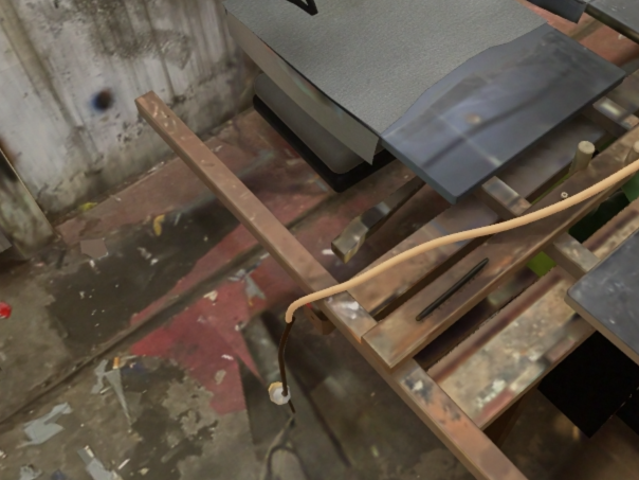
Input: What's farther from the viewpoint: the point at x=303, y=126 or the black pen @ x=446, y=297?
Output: the point at x=303, y=126
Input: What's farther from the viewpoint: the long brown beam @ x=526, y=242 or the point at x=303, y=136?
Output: the point at x=303, y=136
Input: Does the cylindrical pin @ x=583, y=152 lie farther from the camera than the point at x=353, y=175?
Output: no
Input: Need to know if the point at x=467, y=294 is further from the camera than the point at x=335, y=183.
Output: no
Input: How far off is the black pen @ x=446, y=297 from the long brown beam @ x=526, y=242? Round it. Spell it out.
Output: six inches
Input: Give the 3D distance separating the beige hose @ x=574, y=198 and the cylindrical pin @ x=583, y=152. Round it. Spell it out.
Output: three inches
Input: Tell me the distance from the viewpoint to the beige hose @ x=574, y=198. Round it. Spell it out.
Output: thirty-five inches
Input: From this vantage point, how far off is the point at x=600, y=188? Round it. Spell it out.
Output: thirty-six inches
